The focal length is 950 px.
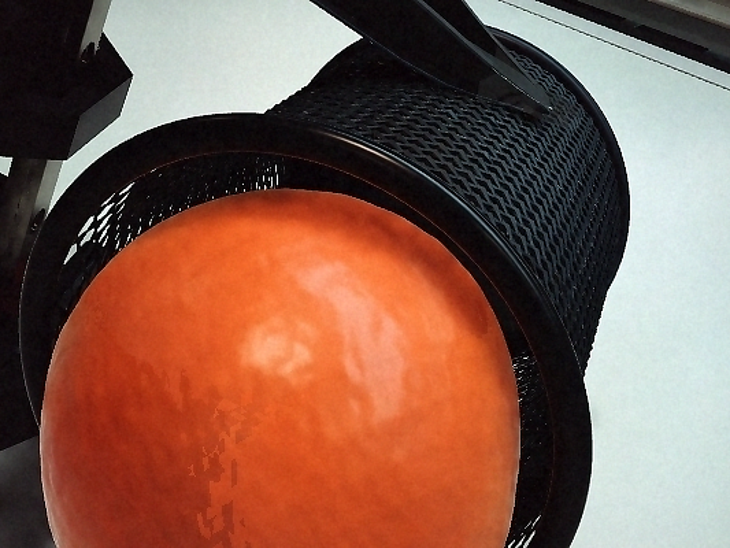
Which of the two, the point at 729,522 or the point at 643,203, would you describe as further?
the point at 643,203

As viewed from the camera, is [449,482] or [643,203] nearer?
[449,482]

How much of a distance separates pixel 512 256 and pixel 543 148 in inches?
2.08

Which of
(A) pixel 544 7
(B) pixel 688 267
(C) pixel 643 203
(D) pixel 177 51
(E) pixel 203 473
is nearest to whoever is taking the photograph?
(E) pixel 203 473

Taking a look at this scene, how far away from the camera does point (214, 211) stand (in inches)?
5.12

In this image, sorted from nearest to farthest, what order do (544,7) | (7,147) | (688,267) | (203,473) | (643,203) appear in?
(203,473) < (7,147) < (688,267) < (643,203) < (544,7)

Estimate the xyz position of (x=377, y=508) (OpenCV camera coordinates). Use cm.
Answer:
(0.1, 2.7, 11.1)

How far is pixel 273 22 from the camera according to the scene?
49.6 cm

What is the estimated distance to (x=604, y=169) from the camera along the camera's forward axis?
19.3 centimetres

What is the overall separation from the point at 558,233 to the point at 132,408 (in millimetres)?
75

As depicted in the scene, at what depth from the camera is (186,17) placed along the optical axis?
0.499m

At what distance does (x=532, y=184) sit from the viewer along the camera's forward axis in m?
0.154

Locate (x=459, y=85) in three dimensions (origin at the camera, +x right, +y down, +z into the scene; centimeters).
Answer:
(1.6, -3.3, 16.6)

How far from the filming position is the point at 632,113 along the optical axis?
424 mm

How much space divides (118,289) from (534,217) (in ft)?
0.208

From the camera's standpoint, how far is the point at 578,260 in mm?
157

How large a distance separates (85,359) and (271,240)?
0.028 m

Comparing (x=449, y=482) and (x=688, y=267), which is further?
(x=688, y=267)

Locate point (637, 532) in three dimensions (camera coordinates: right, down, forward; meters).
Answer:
(0.067, 0.064, 0.235)

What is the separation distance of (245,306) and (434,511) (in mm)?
34

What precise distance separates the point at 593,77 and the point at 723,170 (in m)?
0.094

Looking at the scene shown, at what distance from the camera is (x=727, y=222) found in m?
0.352

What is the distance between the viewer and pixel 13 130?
170 millimetres
